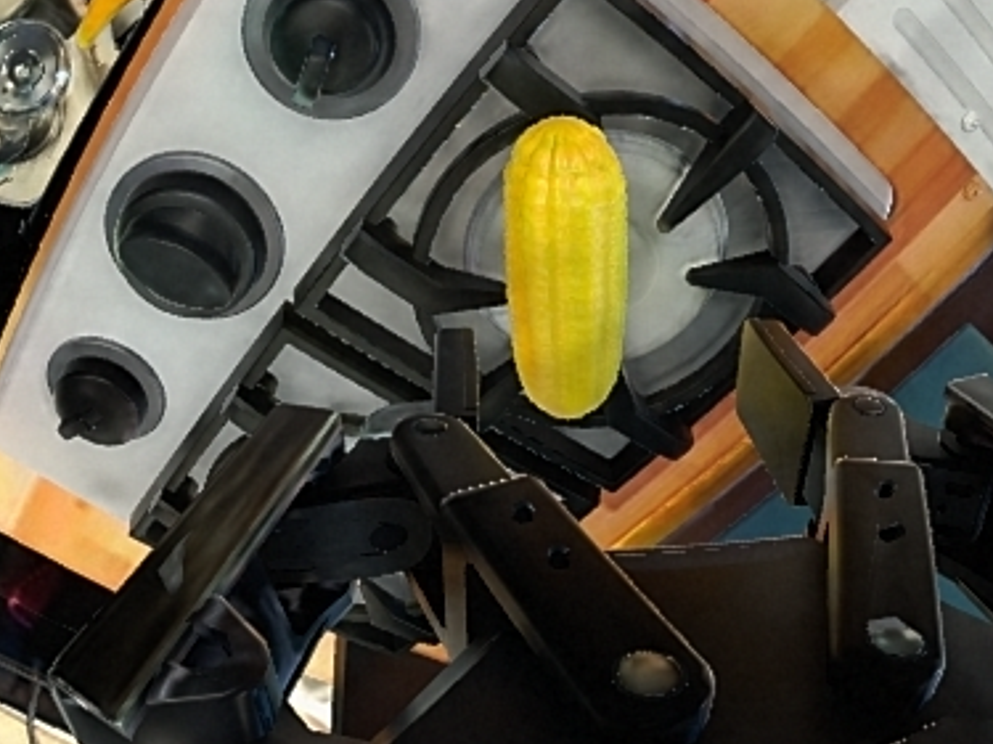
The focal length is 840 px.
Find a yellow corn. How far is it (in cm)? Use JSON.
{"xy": [562, 154], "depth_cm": 19.1}
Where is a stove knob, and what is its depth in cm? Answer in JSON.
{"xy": [205, 229], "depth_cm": 23.3}
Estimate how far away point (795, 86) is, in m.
0.245
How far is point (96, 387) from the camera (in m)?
0.265
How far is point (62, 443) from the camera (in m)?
0.298
